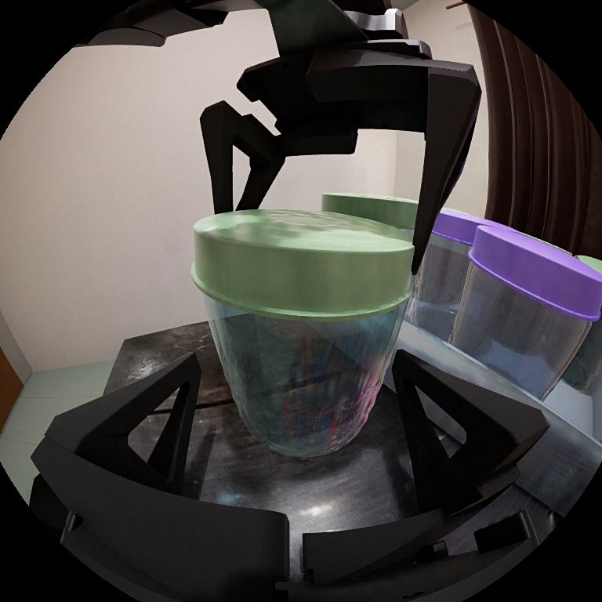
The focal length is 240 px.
Q1. Estimate the camera's range to the purple lid at [562, 273].
a. 1.7cm
b. 5.2cm
c. 1.0cm
d. 3.0cm
A1. b. 5.2cm

Q2. depth check: point [393, 386] vs point [321, 223], which is farther
a. point [321, 223]
b. point [393, 386]
A2. b. point [393, 386]

Q3. Depth reading at point [174, 375]?
a. 8.4cm
b. 14.5cm
A3. a. 8.4cm

Q4. Do you think point [228, 137] or point [381, 217] is closer to the camera?
a. point [228, 137]
b. point [381, 217]
A4. a. point [228, 137]

